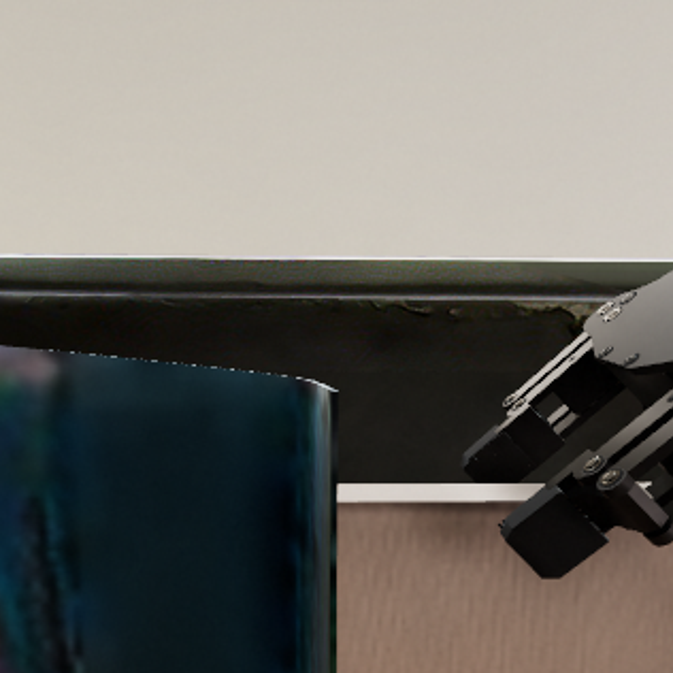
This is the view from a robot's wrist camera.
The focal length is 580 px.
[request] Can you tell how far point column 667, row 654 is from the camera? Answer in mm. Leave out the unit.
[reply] 170
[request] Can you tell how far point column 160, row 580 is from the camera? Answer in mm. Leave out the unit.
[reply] 107
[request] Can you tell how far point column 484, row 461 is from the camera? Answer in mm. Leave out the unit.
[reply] 200
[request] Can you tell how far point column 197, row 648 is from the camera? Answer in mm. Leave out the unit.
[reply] 107
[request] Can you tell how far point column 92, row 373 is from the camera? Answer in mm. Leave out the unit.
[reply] 107
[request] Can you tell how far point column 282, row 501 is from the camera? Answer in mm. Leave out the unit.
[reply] 107
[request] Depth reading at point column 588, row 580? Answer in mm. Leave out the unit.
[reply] 168
